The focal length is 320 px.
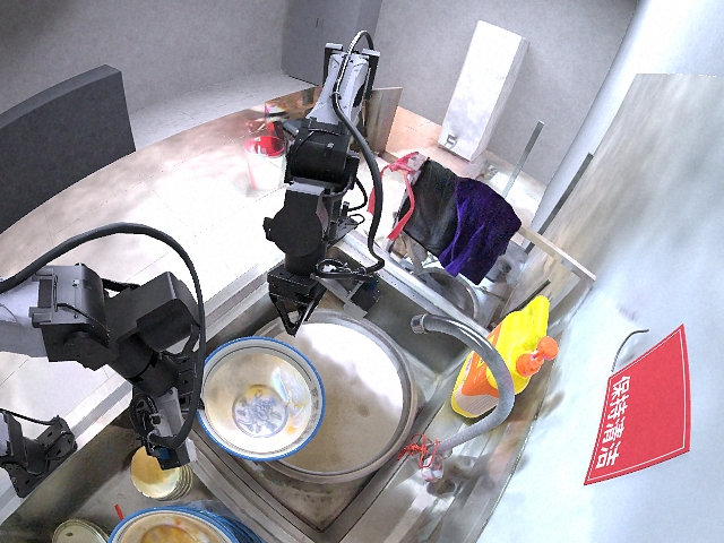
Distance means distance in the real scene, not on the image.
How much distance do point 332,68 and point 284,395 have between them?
1.798 ft

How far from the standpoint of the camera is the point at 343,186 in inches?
15.19

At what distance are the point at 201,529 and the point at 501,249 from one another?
734 millimetres

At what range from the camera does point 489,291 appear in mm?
1383

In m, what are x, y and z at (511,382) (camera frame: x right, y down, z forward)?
(0.152, 0.113, 0.284)

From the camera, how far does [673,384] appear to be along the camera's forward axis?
0.168 meters

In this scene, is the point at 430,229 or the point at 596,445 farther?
the point at 430,229

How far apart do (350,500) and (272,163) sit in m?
2.051

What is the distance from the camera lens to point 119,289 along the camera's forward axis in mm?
261

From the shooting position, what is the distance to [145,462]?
0.448 metres

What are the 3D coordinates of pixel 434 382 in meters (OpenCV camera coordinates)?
(0.192, 0.293, 0.784)

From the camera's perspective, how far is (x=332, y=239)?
2.412 ft

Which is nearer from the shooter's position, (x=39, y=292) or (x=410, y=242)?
(x=39, y=292)

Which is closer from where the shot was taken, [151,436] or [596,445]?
[596,445]

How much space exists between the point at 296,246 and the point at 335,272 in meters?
0.082

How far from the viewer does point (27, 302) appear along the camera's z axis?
5.89 inches

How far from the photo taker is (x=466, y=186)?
53.8cm
